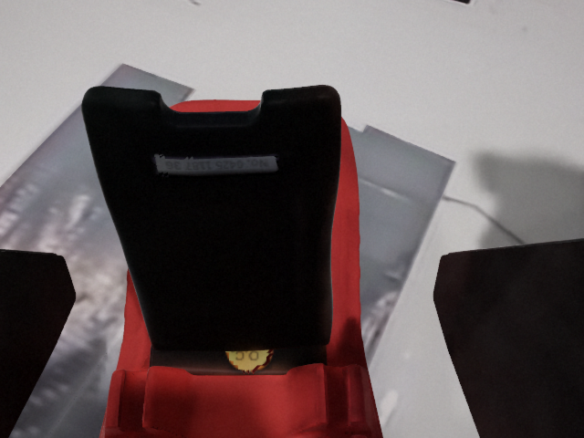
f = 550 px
Operator: Need depth of the surface at (255, 416) from the camera. Report lengths in centimeters. Return JSON.
Robot: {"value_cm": 14.6}
Operator: Of the two, the surface at (539, 390) and the surface at (166, 223), which is closest to the camera? Return JSON.
Robot: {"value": "surface at (539, 390)"}
Operator: Between the red multimeter located at (212, 227) and the surface at (364, 407), what's the distance (centimeters)? Return JSON.
Robot: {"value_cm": 6.2}
Operator: From the camera, how far is the red multimeter located at (212, 227) (centimeters)? Return JSON.
Robot: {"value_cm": 11.9}
Operator: Give the 3D distance separating the surface at (484, 318) and the surface at (146, 242). Report lengths in centimeters. Return JSON.
Robot: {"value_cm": 7.2}
Operator: How far does the surface at (484, 318) lie from the point of view of this shot (centimeters)? Return JSON.
Robot: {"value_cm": 8.6}
Operator: Which is more close to camera, the surface at (320, 104) or the surface at (364, 407)? Return JSON.
Robot: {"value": "surface at (320, 104)"}
Operator: Length of the straight line joining the surface at (255, 416) and the surface at (539, 390) (centimeters)? Return JSON.
Robot: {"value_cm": 9.2}
